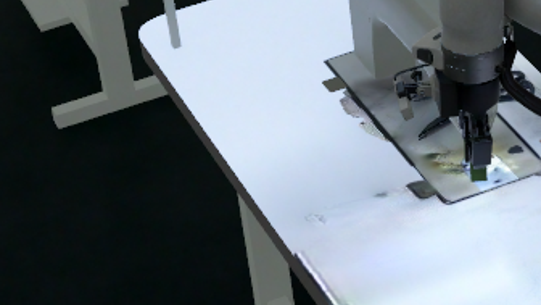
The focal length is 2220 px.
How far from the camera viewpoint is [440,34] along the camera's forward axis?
3131mm

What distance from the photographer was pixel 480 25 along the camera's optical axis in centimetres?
302.6

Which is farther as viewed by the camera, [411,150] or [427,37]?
[411,150]

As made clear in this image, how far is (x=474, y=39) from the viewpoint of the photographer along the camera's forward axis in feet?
9.984

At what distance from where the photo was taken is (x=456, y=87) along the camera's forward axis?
3.106 metres

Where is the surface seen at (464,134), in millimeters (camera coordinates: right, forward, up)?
(276, 3165, 25)

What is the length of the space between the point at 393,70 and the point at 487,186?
0.379 metres

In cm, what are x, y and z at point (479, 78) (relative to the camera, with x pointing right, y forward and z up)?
(28.9, 307.6, 10.3)

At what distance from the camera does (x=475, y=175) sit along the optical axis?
3.193m

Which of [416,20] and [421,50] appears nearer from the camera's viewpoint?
[421,50]

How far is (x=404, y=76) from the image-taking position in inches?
150.97

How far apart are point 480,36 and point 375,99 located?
75.8cm

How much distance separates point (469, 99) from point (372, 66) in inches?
28.86

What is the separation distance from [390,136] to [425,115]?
0.080 metres

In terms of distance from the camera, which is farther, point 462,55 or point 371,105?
point 371,105

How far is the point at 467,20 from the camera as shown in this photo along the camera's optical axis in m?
3.021

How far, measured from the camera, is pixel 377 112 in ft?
12.321
